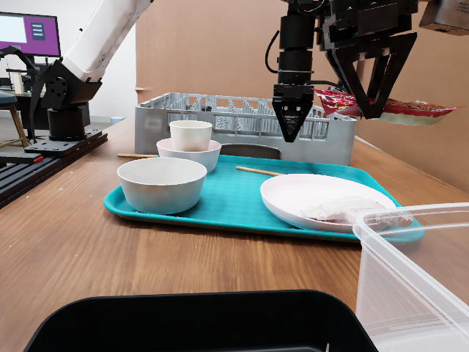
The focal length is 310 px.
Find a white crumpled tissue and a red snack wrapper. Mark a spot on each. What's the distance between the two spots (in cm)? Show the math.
White crumpled tissue: at (347, 207), depth ~ 39.8 cm
Red snack wrapper: at (418, 114), depth ~ 29.8 cm
Difference in the image plane ~ 10.5 cm
Depth difference = 39.8 - 29.8 = 10.0 cm
Total distance = sqrt(difference in the image plane**2 + depth difference**2) = sqrt(10.5**2 + 10.0**2) = 14.5 cm
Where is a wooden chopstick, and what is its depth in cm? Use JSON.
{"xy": [267, 173], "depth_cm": 57.5}
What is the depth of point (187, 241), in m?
0.348
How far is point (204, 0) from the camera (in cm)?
105.6
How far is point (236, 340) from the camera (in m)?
0.209
